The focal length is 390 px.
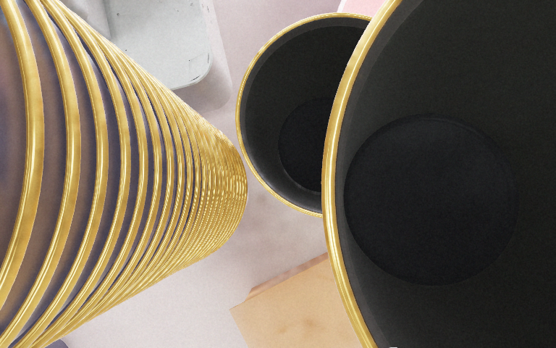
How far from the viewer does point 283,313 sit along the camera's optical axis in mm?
699

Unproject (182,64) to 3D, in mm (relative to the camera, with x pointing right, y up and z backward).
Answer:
(-163, 185, -664)

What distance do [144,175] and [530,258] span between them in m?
0.34

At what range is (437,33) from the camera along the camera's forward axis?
22.9 cm

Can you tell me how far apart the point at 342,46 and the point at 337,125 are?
0.42 m

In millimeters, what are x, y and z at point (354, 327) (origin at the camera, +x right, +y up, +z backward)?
(28, -57, -144)

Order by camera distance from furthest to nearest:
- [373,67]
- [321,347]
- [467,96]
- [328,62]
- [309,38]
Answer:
[321,347]
[328,62]
[309,38]
[467,96]
[373,67]

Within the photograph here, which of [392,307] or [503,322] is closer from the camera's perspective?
[392,307]

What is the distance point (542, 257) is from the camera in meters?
0.34

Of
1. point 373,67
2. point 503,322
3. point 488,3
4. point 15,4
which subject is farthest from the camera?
point 503,322

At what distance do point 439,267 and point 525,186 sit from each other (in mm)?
115

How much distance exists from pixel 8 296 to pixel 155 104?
167 mm

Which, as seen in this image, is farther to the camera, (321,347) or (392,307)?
(321,347)

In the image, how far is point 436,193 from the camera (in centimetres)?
40.7

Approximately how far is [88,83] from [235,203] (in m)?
0.38

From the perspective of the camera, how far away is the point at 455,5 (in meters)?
0.20

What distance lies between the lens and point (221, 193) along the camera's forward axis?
0.47 meters

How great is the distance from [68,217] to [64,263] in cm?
3.6

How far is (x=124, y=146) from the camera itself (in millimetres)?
210

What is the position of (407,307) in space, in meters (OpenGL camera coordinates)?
(0.099, -0.102, -0.299)

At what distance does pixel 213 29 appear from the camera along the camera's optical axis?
0.75 meters

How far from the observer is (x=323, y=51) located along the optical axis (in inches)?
21.40

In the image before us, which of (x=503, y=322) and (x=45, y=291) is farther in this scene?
(x=503, y=322)
